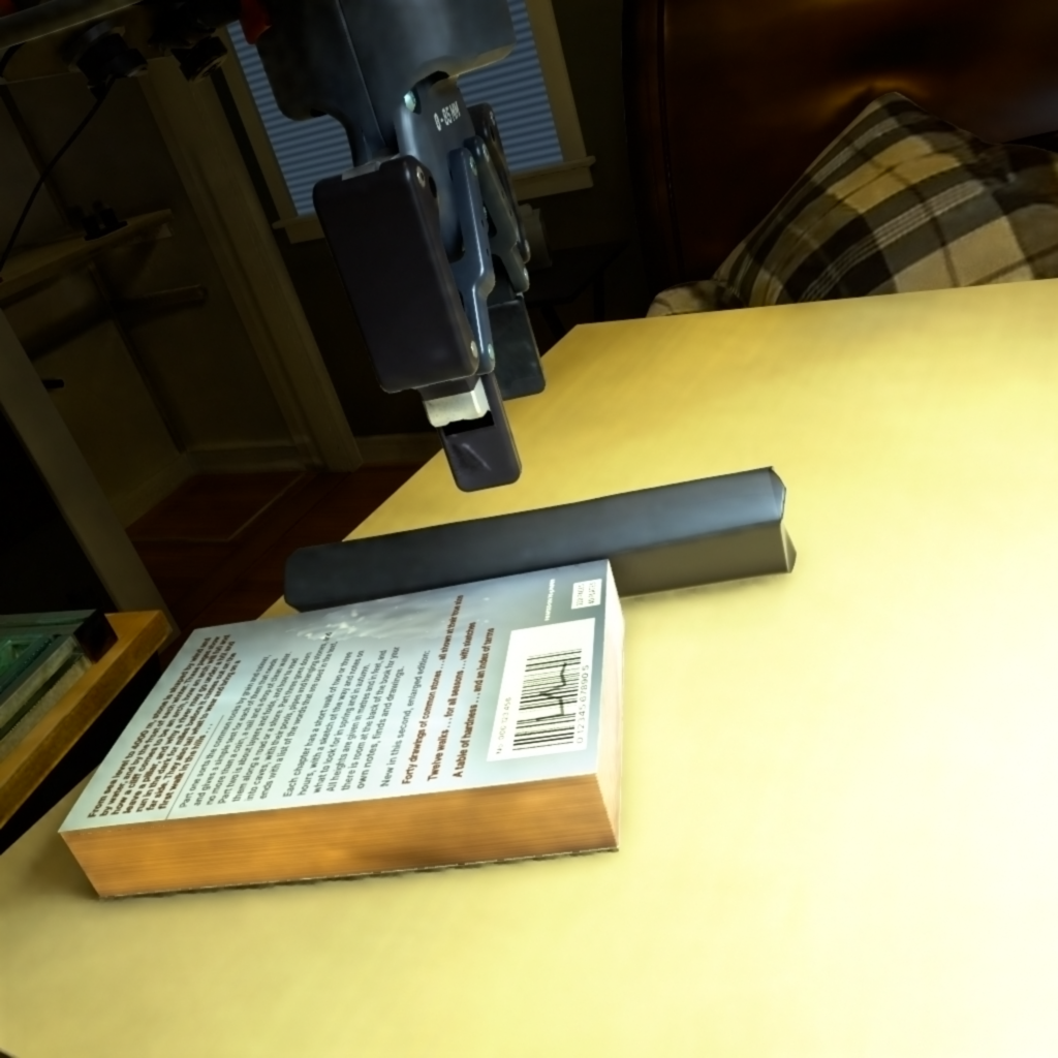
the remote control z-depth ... 343 mm
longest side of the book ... 174 mm
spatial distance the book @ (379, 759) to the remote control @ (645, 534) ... 122 mm
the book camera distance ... 287 mm
